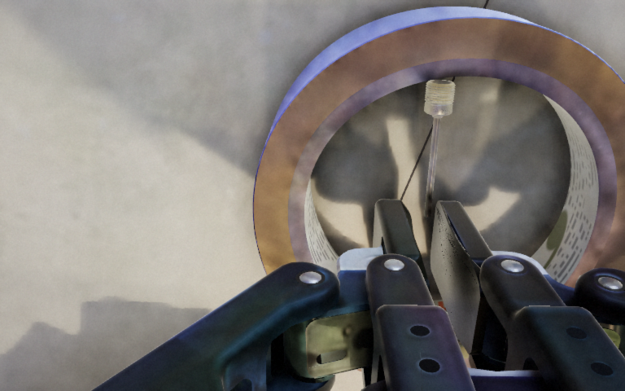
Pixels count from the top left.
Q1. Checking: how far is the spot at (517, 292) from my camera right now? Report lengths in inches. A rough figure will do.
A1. 5 inches.

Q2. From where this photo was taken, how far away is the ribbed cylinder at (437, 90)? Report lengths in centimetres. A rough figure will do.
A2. 15 centimetres.

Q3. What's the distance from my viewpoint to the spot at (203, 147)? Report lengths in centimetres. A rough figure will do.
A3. 16 centimetres.

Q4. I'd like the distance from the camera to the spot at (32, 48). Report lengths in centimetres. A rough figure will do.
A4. 15 centimetres.

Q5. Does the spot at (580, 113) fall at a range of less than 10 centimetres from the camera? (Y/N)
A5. N.

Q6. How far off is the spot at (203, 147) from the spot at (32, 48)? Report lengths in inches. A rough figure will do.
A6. 2 inches.

